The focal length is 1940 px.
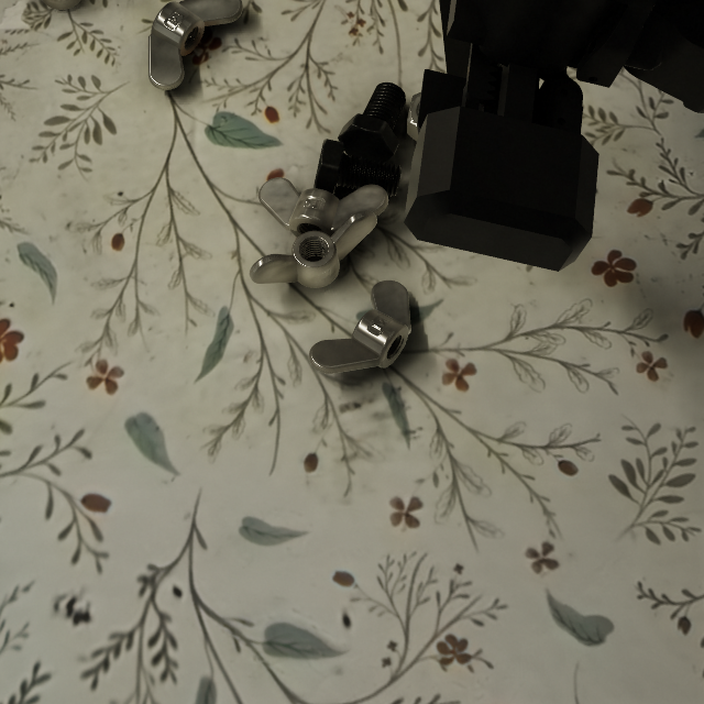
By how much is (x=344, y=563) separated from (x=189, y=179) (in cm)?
18.5

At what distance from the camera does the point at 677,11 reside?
65.9cm

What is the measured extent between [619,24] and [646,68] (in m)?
0.024

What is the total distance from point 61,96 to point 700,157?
274 mm

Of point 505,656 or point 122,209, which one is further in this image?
point 122,209

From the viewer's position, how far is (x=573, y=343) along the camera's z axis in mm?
773

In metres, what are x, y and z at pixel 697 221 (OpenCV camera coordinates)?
(0.142, -0.054, 0.797)

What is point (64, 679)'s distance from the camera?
718mm

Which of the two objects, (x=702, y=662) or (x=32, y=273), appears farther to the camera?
(x=32, y=273)

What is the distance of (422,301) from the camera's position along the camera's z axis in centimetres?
78.5

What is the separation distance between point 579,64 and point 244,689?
0.256 meters

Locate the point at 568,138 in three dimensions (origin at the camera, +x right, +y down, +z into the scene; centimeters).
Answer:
(7.4, -7.3, 66.0)

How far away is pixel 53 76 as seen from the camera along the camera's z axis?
0.843m

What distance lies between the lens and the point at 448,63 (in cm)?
75.4

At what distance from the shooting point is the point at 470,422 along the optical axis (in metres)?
0.759

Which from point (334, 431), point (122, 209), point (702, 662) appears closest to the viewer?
point (702, 662)

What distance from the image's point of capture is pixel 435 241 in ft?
2.171
